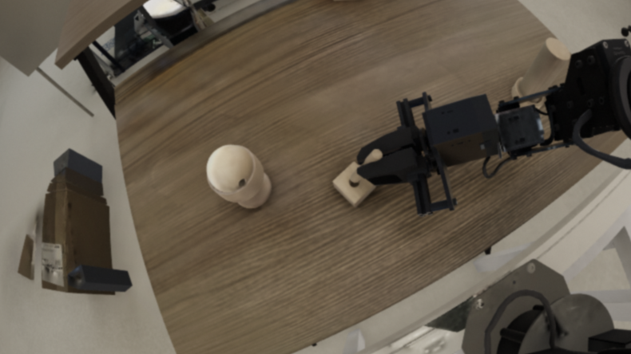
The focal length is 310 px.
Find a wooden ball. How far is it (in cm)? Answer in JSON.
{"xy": [235, 168], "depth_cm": 24.1}
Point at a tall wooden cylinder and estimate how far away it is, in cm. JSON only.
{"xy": [545, 60], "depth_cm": 22.0}
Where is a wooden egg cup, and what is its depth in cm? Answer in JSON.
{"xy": [256, 197], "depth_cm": 30.2}
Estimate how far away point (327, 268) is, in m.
0.283
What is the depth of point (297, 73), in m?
0.343
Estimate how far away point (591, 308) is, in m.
0.170
